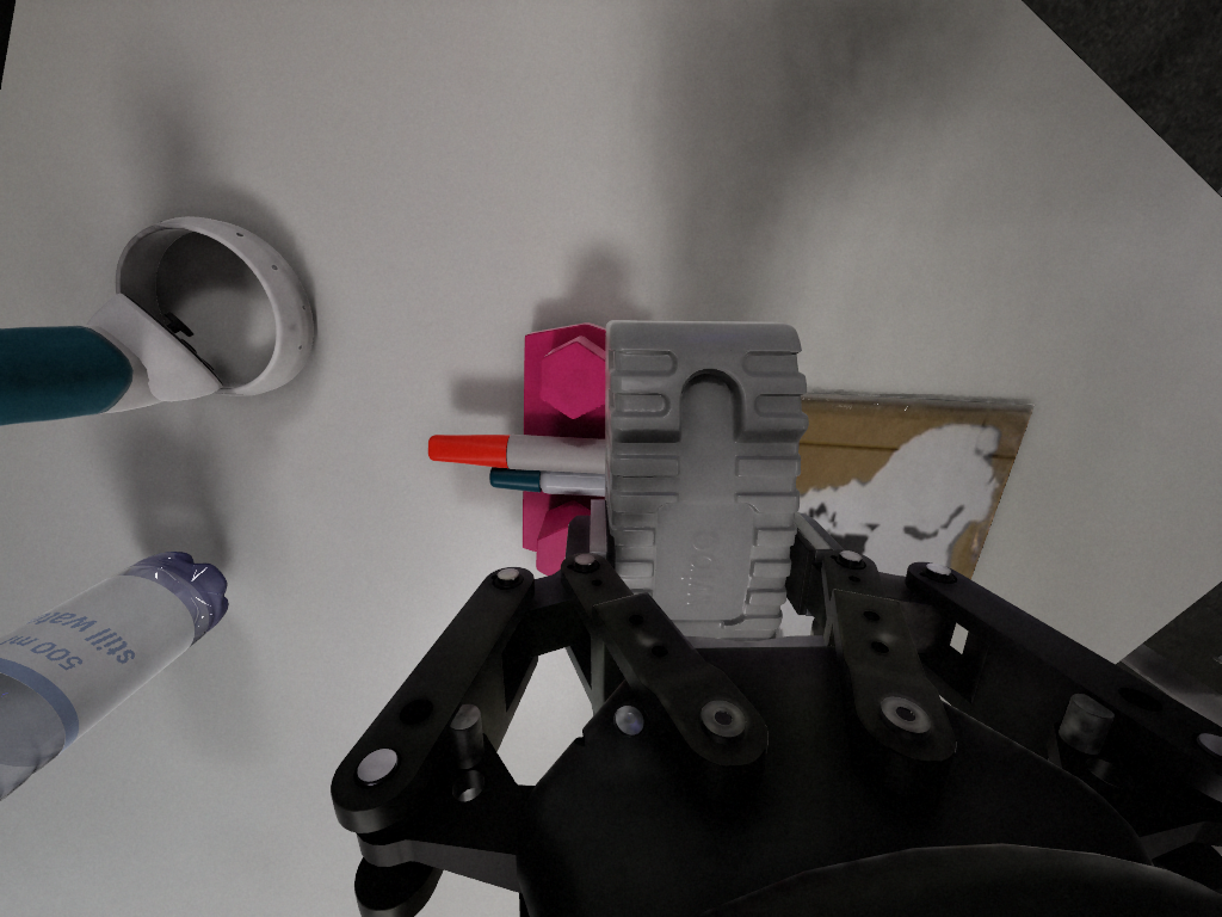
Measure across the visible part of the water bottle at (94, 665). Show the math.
True size ≈ 6.1 cm
Edges: (49, 611), (123, 701)
Size in pixels = √((123 − 49)² + (701 − 611)²) = 117 px
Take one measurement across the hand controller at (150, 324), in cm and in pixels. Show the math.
True size ≈ 8.3 cm
Edges: (139, 233), (160, 402)
Size in pixels = √((160 − 139)² + (402 − 233)²) = 170 px
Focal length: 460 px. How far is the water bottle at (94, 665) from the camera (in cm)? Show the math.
Distance = focal length × true size / size in pixels = 460 × 6.1 / 117 = 24.0 cm
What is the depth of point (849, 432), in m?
0.278
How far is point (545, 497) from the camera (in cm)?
27.6
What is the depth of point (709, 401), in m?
0.134
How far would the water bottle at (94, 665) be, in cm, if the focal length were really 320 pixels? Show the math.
Distance = focal length × true size / size in pixels = 320 × 6.1 / 117 = 16.7 cm
